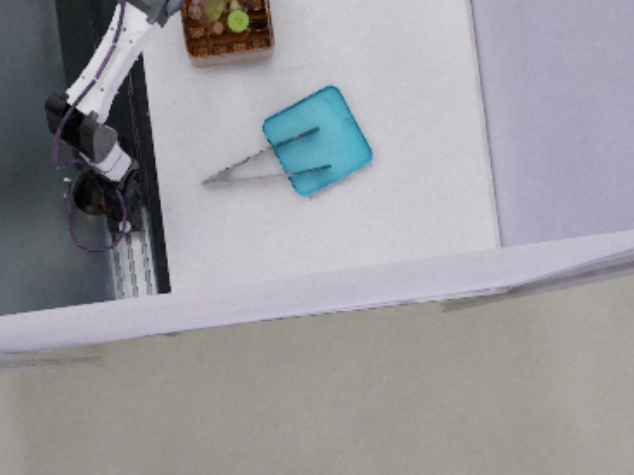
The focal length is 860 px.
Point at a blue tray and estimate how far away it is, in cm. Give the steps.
Pixel: (346, 140)
Endpoints: (296, 101), (338, 179)
Apparent size = √((338 − 296)² + (179 − 101)²) = 89 px
True size ≈ 18.8 cm
Depth = focal length × true size / apparent size = 860 × 18.8 / 89 = 181.7 cm
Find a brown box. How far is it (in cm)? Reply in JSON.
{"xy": [220, 59], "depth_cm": 178.7}
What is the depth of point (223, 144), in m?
1.822
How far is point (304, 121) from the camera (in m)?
1.826
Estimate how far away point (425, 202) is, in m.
1.837
